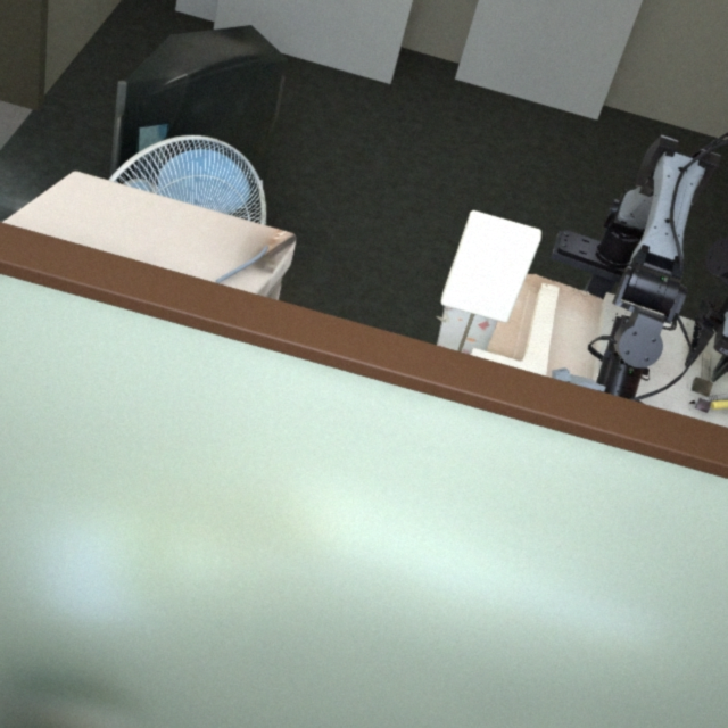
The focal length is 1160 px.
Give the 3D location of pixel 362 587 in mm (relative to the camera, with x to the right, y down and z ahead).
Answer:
(-2, 285, 1480)

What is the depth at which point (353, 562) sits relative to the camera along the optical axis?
145.2 cm

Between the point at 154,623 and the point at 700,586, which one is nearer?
the point at 700,586

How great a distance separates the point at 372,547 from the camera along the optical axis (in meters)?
1.427

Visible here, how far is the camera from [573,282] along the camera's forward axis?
318.9 centimetres

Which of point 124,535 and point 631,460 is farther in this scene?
point 124,535

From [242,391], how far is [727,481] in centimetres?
54.0

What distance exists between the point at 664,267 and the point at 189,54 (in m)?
1.459

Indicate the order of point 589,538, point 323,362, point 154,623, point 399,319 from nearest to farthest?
1. point 323,362
2. point 589,538
3. point 154,623
4. point 399,319

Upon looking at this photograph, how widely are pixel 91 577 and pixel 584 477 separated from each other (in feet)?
2.258

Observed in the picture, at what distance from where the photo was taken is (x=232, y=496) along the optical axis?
1.410 m

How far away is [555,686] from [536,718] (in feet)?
0.267

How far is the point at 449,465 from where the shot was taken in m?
1.315

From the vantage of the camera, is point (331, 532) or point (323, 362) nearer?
point (323, 362)

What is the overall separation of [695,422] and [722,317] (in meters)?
0.522

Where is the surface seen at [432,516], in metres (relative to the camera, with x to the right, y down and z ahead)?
(0.082, 0.181, 1.374)

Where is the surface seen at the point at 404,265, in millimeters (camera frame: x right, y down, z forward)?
(107, -261, 3075)

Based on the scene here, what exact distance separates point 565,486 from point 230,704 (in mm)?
686

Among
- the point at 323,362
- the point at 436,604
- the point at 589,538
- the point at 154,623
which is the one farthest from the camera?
the point at 154,623

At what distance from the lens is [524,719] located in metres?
1.605

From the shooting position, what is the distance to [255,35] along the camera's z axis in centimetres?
279.4

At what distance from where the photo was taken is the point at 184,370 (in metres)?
1.288

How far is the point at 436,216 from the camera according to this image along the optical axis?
10.754ft
